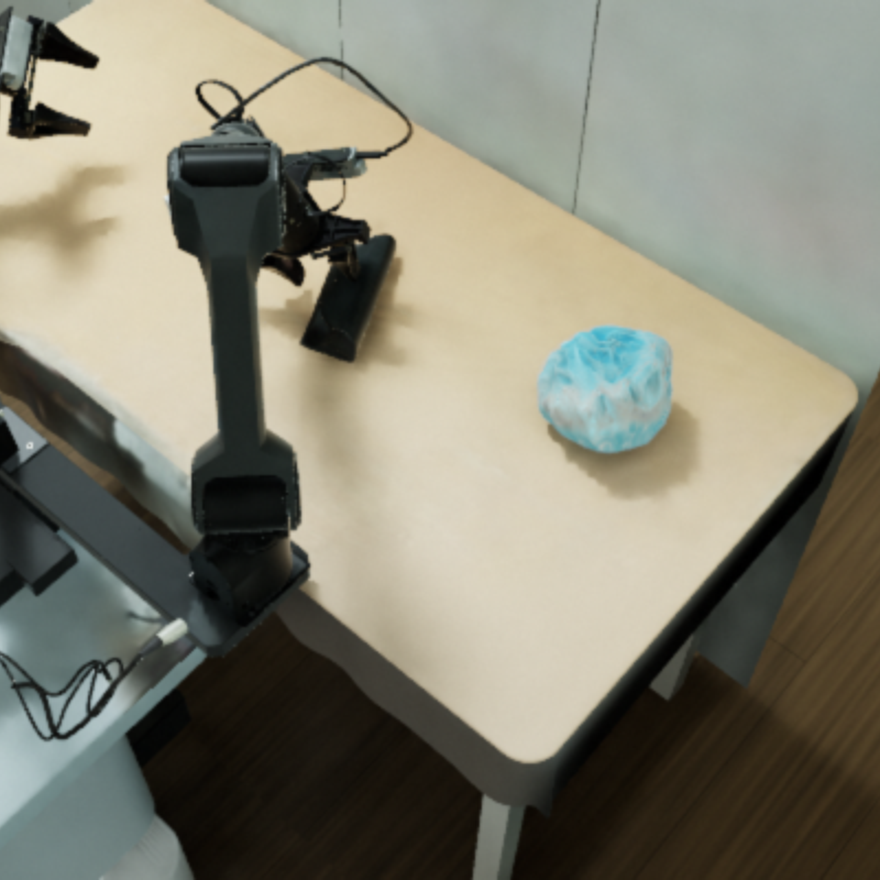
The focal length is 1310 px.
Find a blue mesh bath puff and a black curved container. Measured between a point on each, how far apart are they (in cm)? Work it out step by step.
Blue mesh bath puff: pixel (595, 405), depth ≈ 135.0 cm
Black curved container: pixel (328, 326), depth ≈ 150.6 cm
Difference in the image plane ≈ 29.6 cm
Depth difference = 150.6 − 135.0 = 15.6 cm
Total distance = √(difference in the image plane² + depth difference²) = √(29.6² + 15.6²) = 33.5 cm
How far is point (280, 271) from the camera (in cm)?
151.4
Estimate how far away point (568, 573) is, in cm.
133.7
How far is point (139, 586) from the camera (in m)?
1.294
